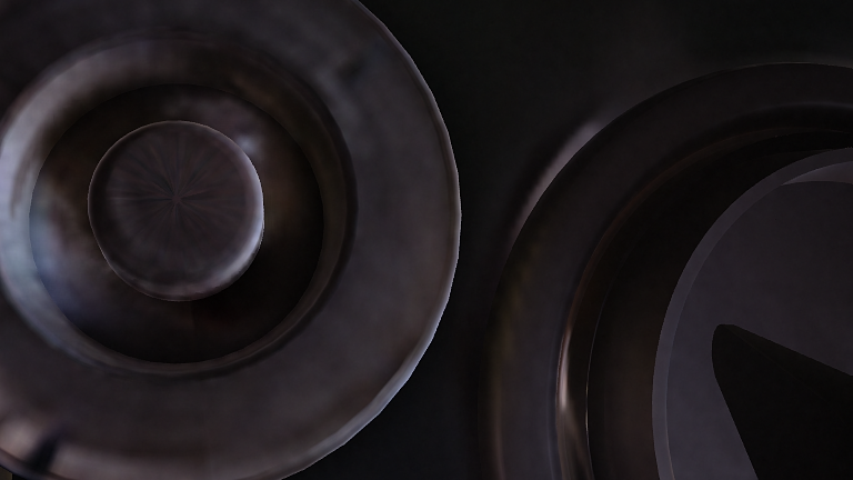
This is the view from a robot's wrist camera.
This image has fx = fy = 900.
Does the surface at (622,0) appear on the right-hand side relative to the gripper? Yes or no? Yes.
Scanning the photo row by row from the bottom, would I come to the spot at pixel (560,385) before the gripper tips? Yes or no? Yes.
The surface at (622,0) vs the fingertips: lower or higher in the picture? Higher.
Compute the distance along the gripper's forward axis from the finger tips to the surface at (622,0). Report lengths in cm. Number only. 17.2
